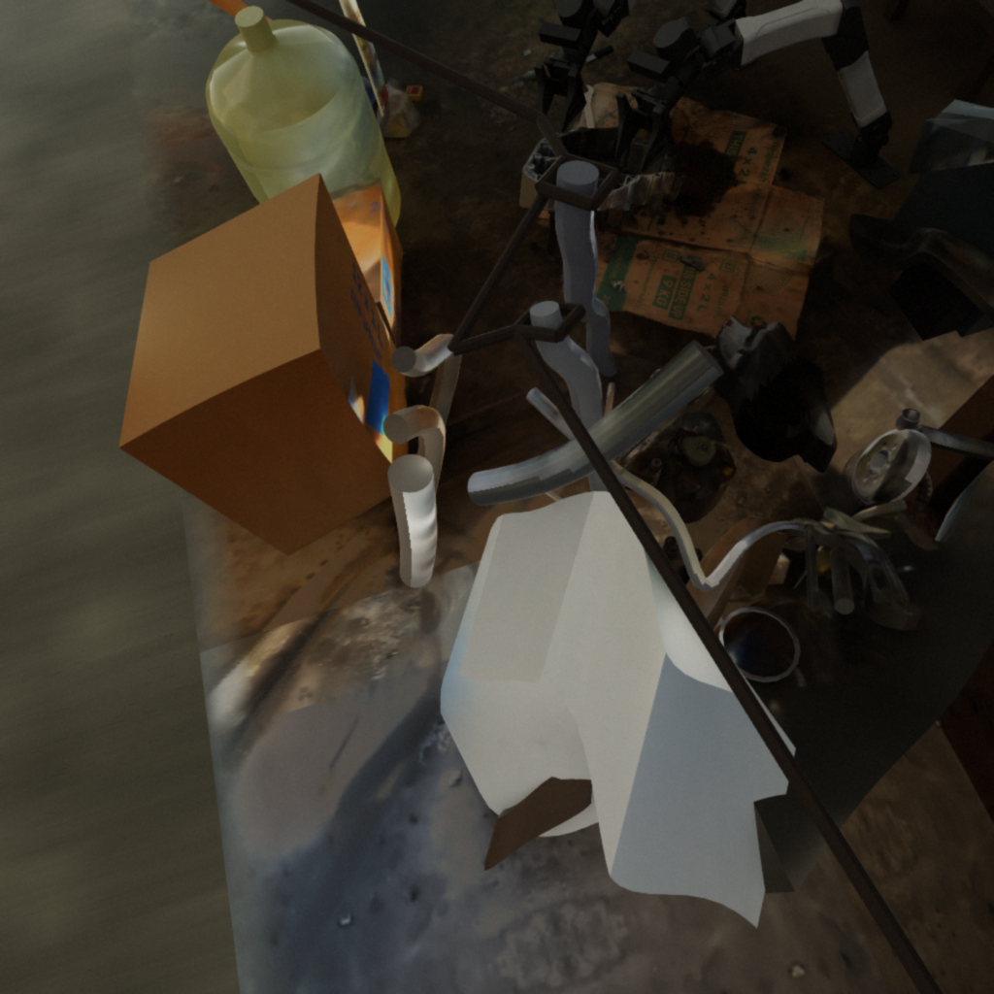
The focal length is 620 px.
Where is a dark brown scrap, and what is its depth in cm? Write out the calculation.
Position in the image: (519, 828)
Endpoints: (522, 800), (543, 833)
Apparent span = √((543 - 522)² + (833 - 800)²) = 39 px
True span ≈ 5.9 cm
Depth = focal length × true span / apparent span = 620 × 5.9 / 39 = 93.8 cm
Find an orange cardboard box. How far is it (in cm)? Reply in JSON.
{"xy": [272, 323], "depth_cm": 86.2}
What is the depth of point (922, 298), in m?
1.299
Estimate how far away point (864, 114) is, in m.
1.375
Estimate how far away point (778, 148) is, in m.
1.535
